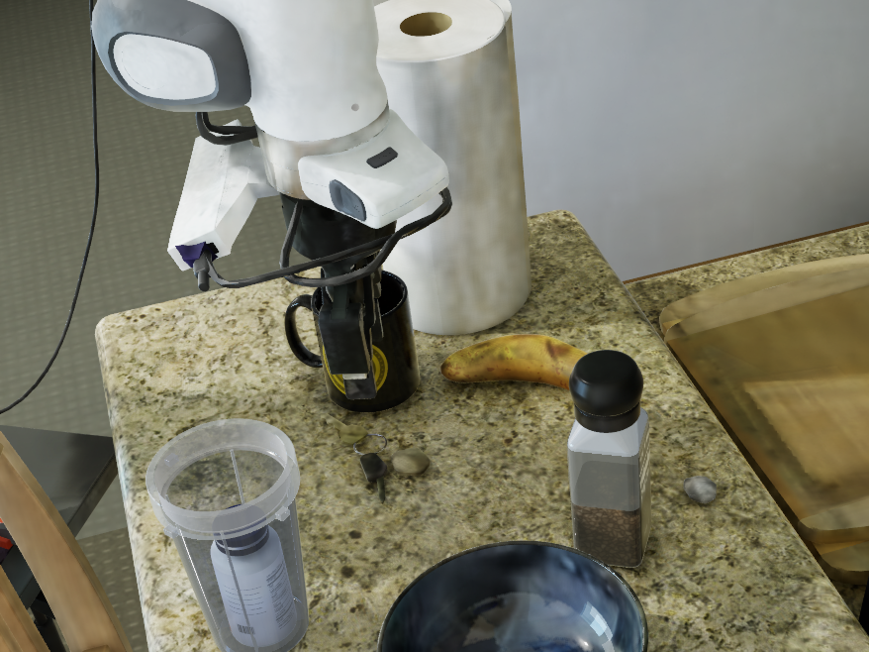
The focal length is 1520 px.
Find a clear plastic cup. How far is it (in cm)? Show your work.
Location: (263, 597)
Opposite edges: (179, 556), (298, 526)
Span in the image = √((298 − 179)² + (556 − 526)²) = 123 px
Actual span ≈ 8.4 cm
Depth = focal length × actual span ÷ span in the image = 1520 × 8.4 ÷ 123 = 103.8 cm
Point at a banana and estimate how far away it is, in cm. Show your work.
Location: (520, 366)
Opposite edges: (512, 380), (516, 333)
Span in the image = √((516 − 512)² + (380 − 333)²) = 47 px
Actual span ≈ 4.1 cm
Depth = focal length × actual span ÷ span in the image = 1520 × 4.1 ÷ 47 = 132.6 cm
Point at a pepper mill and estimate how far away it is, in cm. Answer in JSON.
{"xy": [606, 460], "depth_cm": 108.9}
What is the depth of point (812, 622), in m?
1.098
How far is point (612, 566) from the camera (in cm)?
115.8
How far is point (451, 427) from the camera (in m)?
1.305
